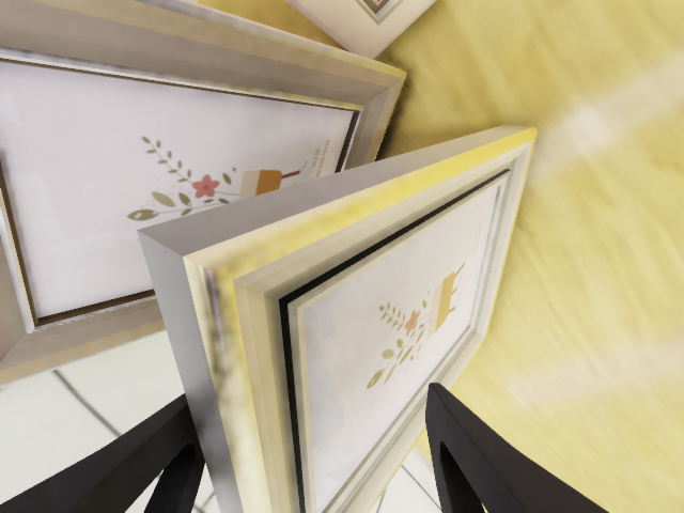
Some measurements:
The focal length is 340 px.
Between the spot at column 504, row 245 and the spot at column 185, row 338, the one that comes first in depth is the spot at column 185, row 338.
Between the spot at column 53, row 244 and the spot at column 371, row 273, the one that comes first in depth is the spot at column 371, row 273.
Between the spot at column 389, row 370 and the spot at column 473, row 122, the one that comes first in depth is the spot at column 389, row 370.
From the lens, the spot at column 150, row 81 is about 111 millimetres away.
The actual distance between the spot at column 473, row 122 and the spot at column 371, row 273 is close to 138 millimetres.
